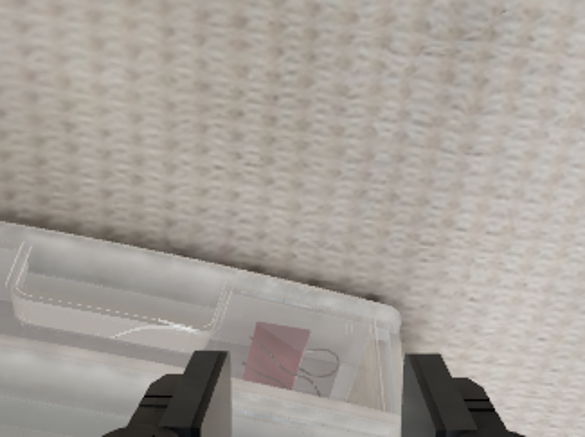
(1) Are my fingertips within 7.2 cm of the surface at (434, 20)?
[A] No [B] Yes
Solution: [A]
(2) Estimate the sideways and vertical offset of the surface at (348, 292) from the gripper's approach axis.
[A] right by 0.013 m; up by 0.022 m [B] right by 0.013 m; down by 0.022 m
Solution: [B]
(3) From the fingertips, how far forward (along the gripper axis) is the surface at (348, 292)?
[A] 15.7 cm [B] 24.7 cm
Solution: [A]
